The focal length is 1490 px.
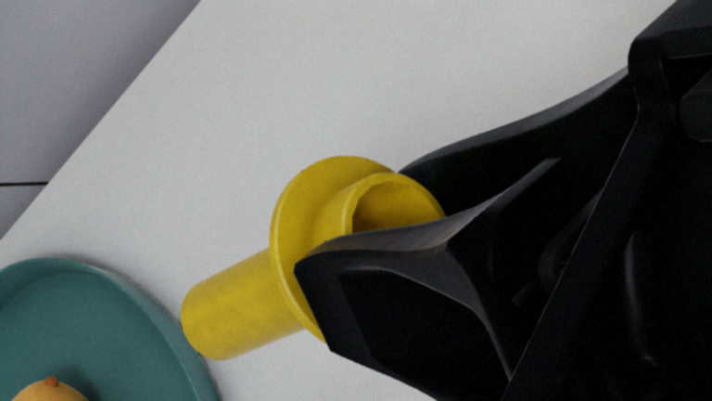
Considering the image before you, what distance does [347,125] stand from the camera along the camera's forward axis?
0.580m

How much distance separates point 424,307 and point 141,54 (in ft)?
1.391

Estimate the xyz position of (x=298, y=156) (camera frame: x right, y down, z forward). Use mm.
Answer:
(-23, -18, 598)

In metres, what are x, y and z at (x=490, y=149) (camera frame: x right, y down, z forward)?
(0.026, -0.010, 0.287)

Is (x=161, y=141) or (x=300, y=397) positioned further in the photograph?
(x=161, y=141)

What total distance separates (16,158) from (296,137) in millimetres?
164

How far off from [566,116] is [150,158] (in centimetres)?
40.8

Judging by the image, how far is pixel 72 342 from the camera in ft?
2.275

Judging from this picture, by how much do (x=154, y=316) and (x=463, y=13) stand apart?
0.638 feet

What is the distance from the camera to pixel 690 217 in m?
0.214

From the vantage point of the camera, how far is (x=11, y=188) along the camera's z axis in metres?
0.715

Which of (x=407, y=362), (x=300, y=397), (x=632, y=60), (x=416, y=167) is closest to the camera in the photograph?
(x=632, y=60)

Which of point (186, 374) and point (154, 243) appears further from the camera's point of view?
point (154, 243)

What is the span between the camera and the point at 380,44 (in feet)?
1.860

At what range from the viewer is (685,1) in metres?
0.228

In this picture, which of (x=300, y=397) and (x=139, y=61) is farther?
(x=139, y=61)

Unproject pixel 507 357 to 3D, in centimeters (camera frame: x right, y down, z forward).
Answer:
(2.3, 2.4, 22.8)

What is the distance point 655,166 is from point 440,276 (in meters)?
0.041

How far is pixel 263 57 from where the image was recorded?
0.609 metres

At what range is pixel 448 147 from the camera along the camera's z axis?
0.986ft

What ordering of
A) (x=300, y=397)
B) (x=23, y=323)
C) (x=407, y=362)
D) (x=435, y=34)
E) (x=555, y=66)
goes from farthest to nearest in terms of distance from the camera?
(x=23, y=323)
(x=300, y=397)
(x=435, y=34)
(x=555, y=66)
(x=407, y=362)

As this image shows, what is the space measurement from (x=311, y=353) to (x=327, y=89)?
10.6cm

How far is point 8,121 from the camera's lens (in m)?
0.662
